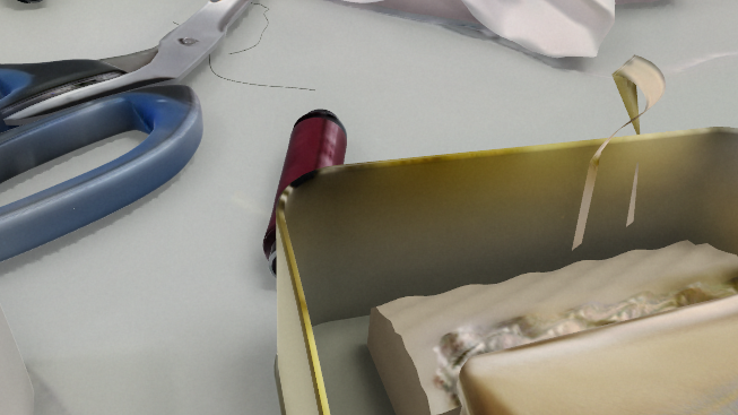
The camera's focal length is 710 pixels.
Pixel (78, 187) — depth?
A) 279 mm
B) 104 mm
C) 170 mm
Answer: C)
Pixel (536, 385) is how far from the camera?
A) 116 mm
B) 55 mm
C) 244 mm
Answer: A)
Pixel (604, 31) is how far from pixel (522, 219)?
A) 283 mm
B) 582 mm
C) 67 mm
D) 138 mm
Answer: D)
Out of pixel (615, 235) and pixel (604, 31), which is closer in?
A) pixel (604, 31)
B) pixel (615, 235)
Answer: B)
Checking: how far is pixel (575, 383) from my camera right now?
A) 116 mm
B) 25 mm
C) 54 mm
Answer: A)
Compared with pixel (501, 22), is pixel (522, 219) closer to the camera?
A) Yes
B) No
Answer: A)
